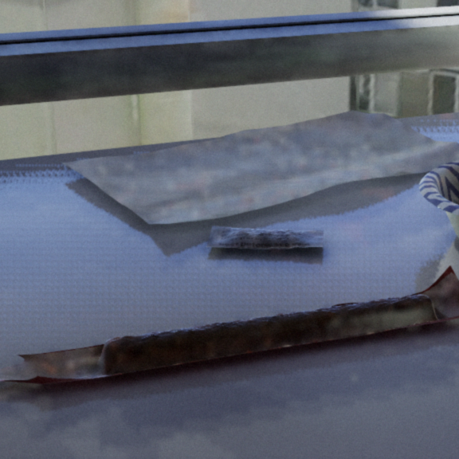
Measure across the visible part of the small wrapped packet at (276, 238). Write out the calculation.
Real span ≈ 7.5 cm
Endpoints: (209, 236), (322, 241)
Span in pixels = √((322 - 209)² + (241 - 236)²) = 113 px
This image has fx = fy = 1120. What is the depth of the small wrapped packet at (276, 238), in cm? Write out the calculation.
Depth = focal length × real span / span in pixels = 1120 × 7.5 / 113 = 74.3 cm
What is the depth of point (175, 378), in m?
0.569
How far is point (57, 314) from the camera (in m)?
0.636
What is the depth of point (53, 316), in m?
0.633
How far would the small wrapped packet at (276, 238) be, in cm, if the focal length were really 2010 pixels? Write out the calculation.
Depth = focal length × real span / span in pixels = 2010 × 7.5 / 113 = 133.4 cm
